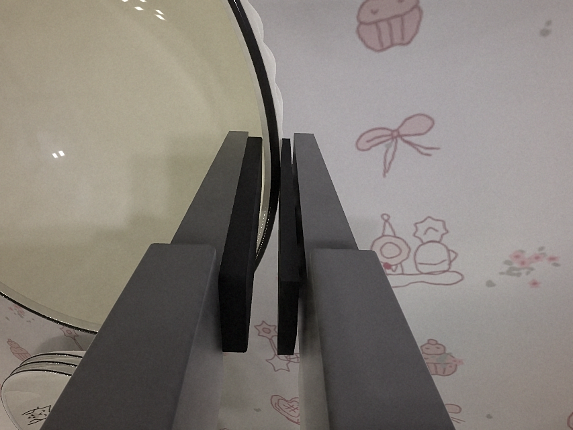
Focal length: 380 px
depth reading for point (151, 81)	13 cm
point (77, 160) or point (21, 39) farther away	point (77, 160)
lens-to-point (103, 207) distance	14 cm
